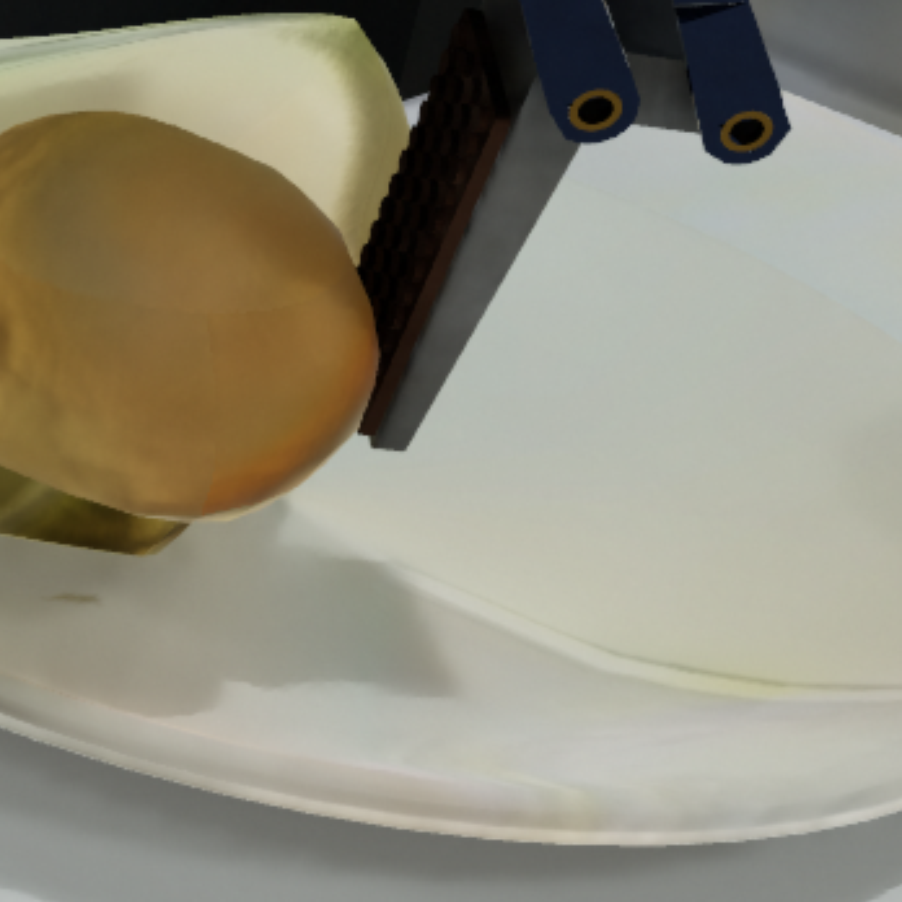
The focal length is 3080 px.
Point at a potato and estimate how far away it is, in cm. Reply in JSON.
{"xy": [84, 294], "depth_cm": 34.5}
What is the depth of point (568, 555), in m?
0.480
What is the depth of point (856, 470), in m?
0.507
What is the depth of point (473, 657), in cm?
44.3
